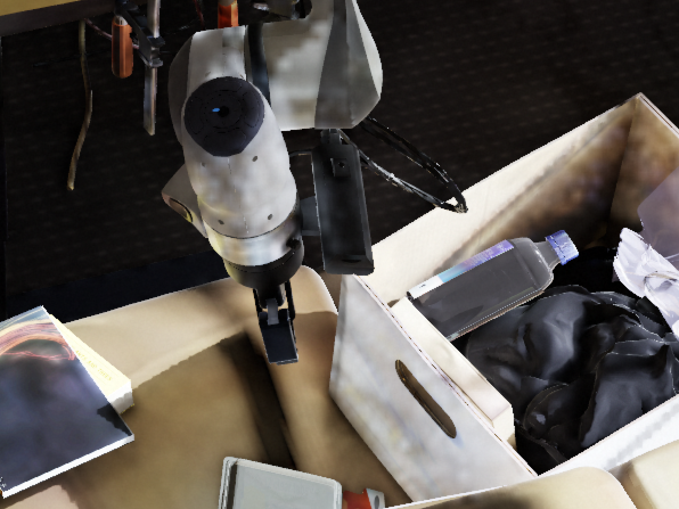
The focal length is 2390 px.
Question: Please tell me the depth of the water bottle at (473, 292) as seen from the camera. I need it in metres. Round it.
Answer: ~2.5 m

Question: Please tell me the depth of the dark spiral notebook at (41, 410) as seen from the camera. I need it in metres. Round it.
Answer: ~2.5 m

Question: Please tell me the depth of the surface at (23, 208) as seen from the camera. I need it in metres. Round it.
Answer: ~3.4 m

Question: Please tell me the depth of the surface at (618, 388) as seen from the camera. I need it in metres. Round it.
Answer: ~2.3 m

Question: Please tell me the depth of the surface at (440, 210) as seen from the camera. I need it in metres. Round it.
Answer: ~2.4 m

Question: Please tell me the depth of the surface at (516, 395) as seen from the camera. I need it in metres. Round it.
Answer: ~2.4 m

